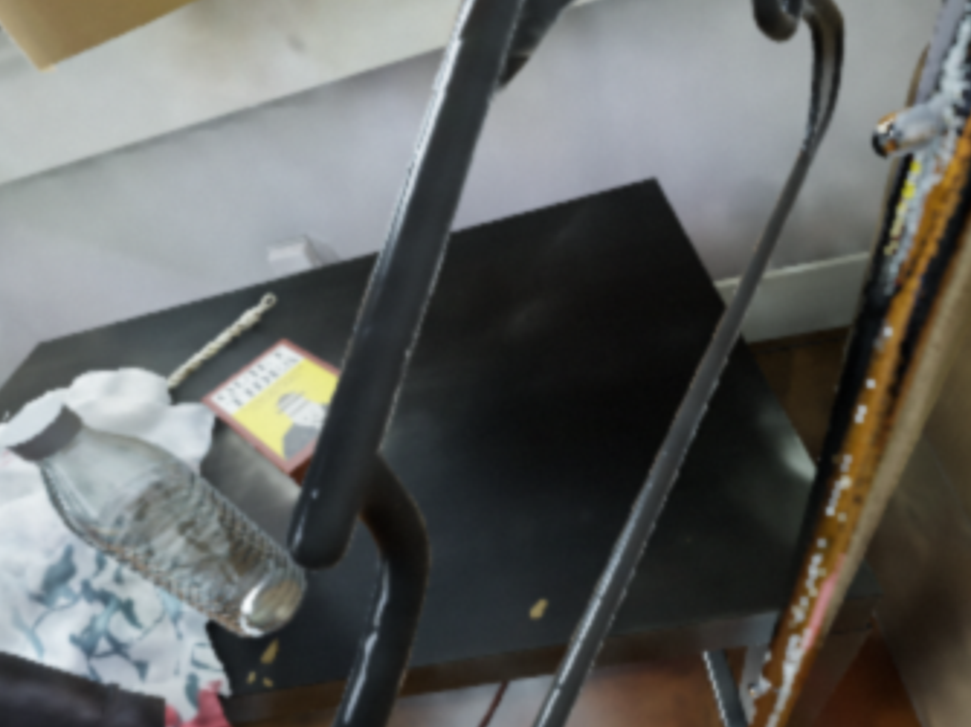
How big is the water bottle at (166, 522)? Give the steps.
Real size ≈ 17.5 cm
Endpoints: (60, 451), (298, 610)
Size in the image = √((298 − 60)² + (610 − 451)²) = 286 px
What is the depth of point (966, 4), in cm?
8.7
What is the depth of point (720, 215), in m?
0.902
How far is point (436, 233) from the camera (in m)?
0.060
